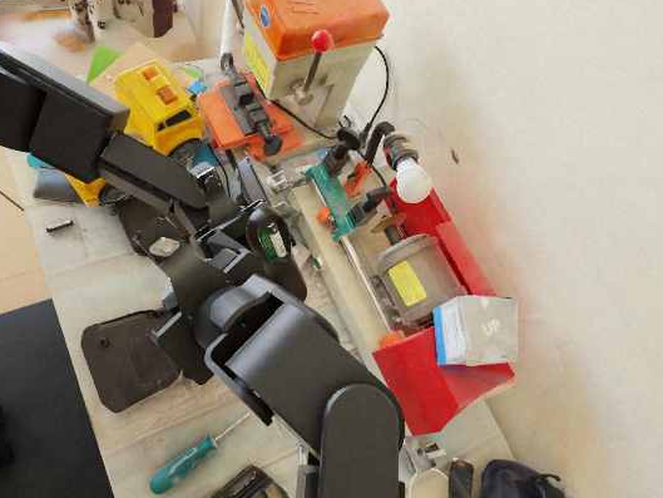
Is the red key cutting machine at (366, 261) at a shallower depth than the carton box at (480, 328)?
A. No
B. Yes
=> A.
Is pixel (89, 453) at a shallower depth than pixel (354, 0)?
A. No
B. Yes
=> A.
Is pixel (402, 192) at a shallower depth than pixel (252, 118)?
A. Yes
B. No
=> A.
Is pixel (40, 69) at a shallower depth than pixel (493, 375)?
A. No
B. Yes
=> B.
